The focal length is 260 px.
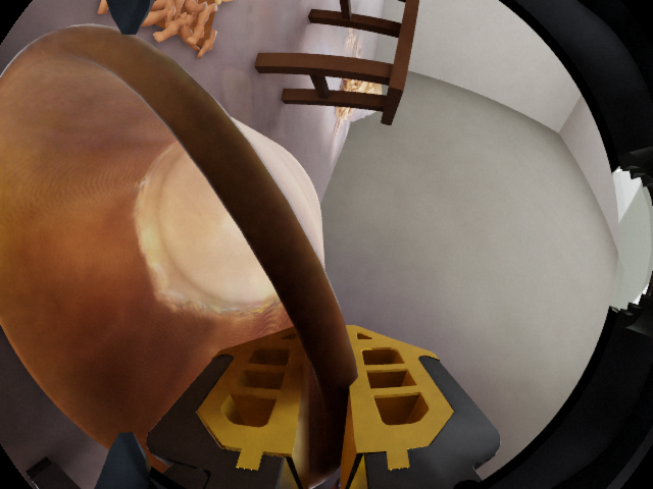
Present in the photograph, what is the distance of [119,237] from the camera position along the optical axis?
215 mm

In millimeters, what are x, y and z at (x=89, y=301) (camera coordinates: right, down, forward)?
(-218, 52, 169)

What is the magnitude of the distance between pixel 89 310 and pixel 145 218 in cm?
12.4

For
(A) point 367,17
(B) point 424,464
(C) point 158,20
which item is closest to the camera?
(B) point 424,464

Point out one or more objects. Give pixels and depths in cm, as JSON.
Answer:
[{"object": "low wooden stool", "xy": [307, 65], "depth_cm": 37.0}]

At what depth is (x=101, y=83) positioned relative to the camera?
6.8 centimetres

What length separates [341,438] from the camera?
6.1cm

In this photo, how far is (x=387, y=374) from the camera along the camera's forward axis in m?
0.060

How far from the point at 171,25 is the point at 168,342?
332 millimetres

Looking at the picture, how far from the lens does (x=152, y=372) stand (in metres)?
0.185

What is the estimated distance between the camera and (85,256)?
170 millimetres

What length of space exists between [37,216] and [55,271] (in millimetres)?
53

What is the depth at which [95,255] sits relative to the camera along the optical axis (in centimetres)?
18.3

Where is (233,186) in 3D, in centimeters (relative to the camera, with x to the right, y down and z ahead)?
(-1.5, -0.9, 3.9)

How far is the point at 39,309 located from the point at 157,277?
5.94 inches

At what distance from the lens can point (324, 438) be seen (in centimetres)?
6.6

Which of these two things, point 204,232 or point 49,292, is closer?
point 49,292
